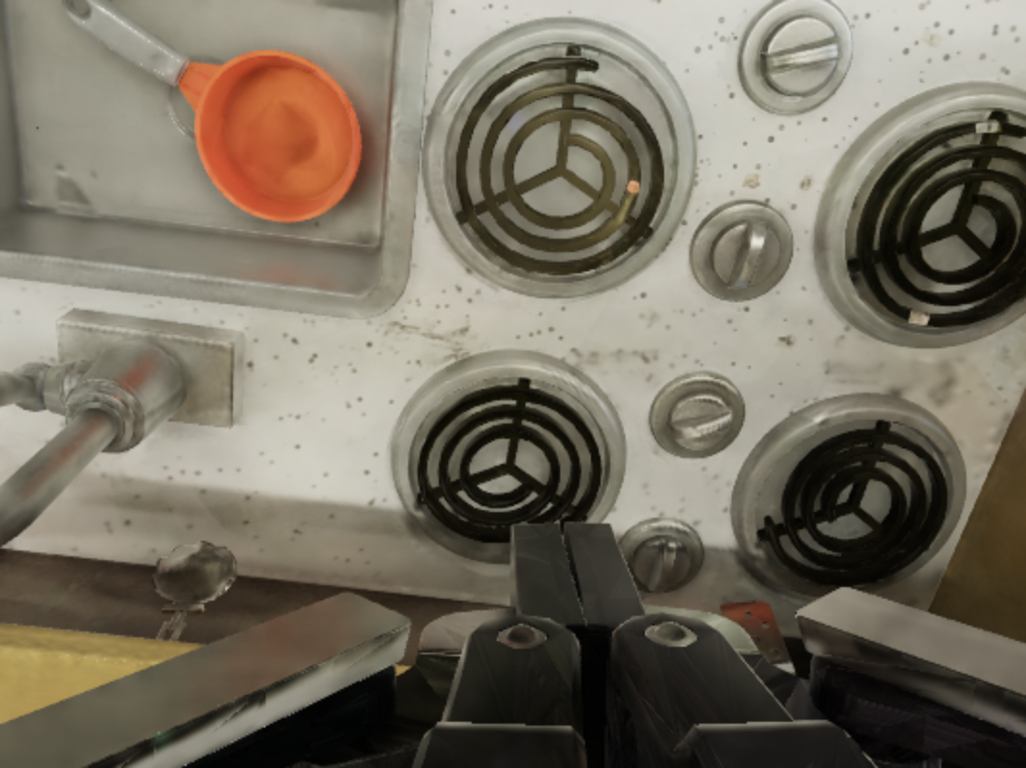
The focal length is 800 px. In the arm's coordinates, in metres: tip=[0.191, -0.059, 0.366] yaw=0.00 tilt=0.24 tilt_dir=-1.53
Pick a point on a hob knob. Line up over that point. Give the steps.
Hob knob: at (784, 58)
Spot straight below the gripper: (510, 220)
Error right in the picture ≈ 0.123 m
Error up in the picture ≈ 0.075 m
Picture right, in the arm's axes = (cos(yaw), sin(yaw)) = (cos(0.00), sin(0.00)) = (1.000, 0.000)
Picture up, in the arm's axes = (-sin(yaw), cos(yaw)) = (0.000, 1.000)
Move = error right × picture right + error up × picture up = 0.123 × (1.000, 0.000) + 0.075 × (0.000, 1.000) = (0.123, 0.075) m
New position = tip + move = (0.191, -0.059) + (0.123, 0.075) = (0.314, 0.016) m
Distance to move = √(0.123² + 0.075²) = 0.144 m
Already lined up (within 0.02 m)? 0.144 ≥ 0.02, so no
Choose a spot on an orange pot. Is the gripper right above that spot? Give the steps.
Orange pot: at (305, 126)
Spot straight below the gripper: (510, 220)
Error right in the picture ≈ -0.115 m
Error up in the picture ≈ 0.038 m
Picture right, in the arm's axes = (cos(yaw), sin(yaw)) = (cos(0.00), sin(0.00)) = (1.000, 0.000)
Picture up, in the arm's axes = (-sin(yaw), cos(yaw)) = (0.000, 1.000)
Move = error right × picture right + error up × picture up = -0.115 × (1.000, 0.000) + 0.038 × (0.000, 1.000) = (-0.115, 0.038) m
New position = tip + move = (0.191, -0.059) + (-0.115, 0.038) = (0.076, -0.021) m
Distance to move = √((-0.115)² + 0.038²) = 0.121 m
Lined up (within 0.02 m)? 0.121 ≥ 0.02, so no
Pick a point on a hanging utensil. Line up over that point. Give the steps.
Hanging utensil: at (203, 570)
Spot straight below the gripper: (510, 220)
Error right in the picture ≈ -0.157 m
Error up in the picture ≈ -0.166 m
Picture right, in the arm's axes = (cos(yaw), sin(yaw)) = (cos(0.00), sin(0.00)) = (1.000, 0.000)
Picture up, in the arm's axes = (-sin(yaw), cos(yaw)) = (0.000, 1.000)
Move = error right × picture right + error up × picture up = -0.157 × (1.000, 0.000) + (-0.166) × (0.000, 1.000) = (-0.157, -0.166) m
New position = tip + move = (0.191, -0.059) + (-0.157, -0.166) = (0.034, -0.225) m
Distance to move = √((-0.157)² + (-0.166)²) = 0.228 m
Already lined up (within 0.02 m)? 0.228 ≥ 0.02, so no
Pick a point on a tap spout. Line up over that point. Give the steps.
Tap spout: at (35, 495)
Spot straight below the gripper: (510, 220)
Error right in the picture ≈ -0.184 m
Error up in the picture ≈ -0.079 m
Picture right, in the arm's axes = (cos(yaw), sin(yaw)) = (cos(0.00), sin(0.00)) = (1.000, 0.000)
Picture up, in the arm's axes = (-sin(yaw), cos(yaw)) = (0.000, 1.000)
Move = error right × picture right + error up × picture up = -0.184 × (1.000, 0.000) + (-0.079) × (0.000, 1.000) = (-0.184, -0.079) m
New position = tip + move = (0.191, -0.059) + (-0.184, -0.079) = (0.007, -0.138) m
Distance to move = √((-0.184)² + (-0.079)²) = 0.200 m
Already lined up (within 0.02 m)? 0.200 ≥ 0.02, so no
